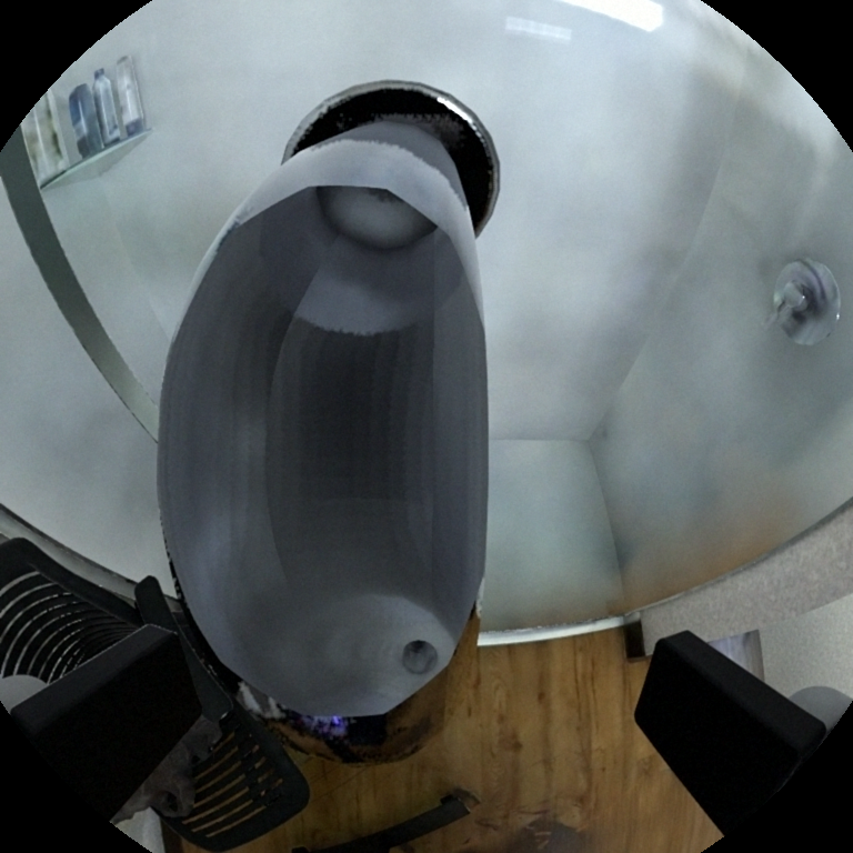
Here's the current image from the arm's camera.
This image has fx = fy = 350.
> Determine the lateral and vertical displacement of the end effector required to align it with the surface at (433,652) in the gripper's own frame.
0.6 cm right, then 7.1 cm down
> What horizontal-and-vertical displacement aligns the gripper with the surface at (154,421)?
8.0 cm left, then 5.2 cm up
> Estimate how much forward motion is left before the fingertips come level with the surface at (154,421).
2.3 cm
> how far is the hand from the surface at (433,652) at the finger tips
13.3 cm
